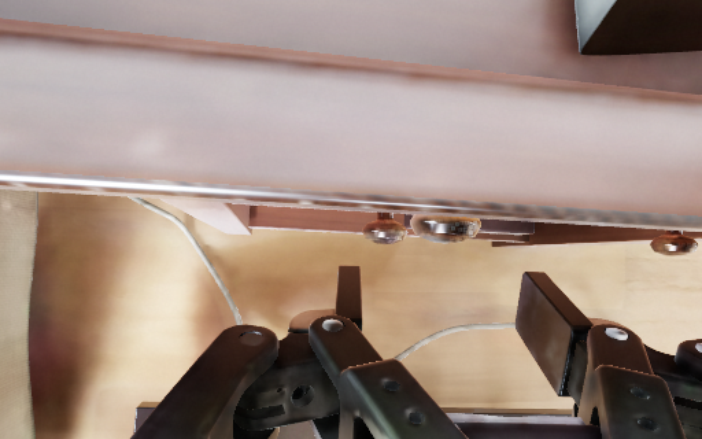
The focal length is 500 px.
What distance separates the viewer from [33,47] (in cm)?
7.4

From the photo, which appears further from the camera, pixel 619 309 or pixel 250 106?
pixel 619 309

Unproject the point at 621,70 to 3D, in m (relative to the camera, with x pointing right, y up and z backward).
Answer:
(0.061, 0.033, -0.111)

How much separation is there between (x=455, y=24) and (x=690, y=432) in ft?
0.351

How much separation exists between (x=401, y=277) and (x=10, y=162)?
2.373ft

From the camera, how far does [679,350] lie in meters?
0.116

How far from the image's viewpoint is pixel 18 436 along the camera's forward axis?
59.8 cm

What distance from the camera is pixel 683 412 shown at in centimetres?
11.5

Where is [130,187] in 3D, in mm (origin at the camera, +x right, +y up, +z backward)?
(-29, 4, -67)

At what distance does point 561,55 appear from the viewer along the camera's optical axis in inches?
4.30

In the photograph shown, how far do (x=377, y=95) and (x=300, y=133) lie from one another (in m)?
0.016

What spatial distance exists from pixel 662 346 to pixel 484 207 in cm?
93.4

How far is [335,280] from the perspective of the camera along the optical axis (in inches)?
29.69

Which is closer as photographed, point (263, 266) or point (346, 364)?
point (346, 364)

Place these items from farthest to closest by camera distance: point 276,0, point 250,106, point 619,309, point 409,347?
point 619,309 → point 409,347 → point 276,0 → point 250,106

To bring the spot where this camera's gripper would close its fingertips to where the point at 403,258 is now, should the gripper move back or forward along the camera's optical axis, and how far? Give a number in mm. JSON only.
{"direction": "forward", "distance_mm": 605}

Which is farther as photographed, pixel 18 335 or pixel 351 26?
pixel 18 335

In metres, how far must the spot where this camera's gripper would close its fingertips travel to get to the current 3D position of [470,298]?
0.645

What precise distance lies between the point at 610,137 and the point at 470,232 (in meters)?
0.096

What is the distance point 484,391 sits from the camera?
0.778 meters

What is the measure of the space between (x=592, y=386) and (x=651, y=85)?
6.8 cm

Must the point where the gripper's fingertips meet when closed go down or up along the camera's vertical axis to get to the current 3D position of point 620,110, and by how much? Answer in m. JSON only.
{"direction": "up", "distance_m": 0.044}

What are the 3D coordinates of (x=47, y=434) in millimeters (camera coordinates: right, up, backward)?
(-412, -291, -676)

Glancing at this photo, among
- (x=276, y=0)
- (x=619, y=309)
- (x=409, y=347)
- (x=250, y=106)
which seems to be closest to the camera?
(x=250, y=106)

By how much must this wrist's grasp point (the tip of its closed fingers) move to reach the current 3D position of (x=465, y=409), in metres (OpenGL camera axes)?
(0.126, -0.234, -0.508)

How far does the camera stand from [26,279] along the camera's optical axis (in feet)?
2.077

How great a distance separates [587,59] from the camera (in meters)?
0.110
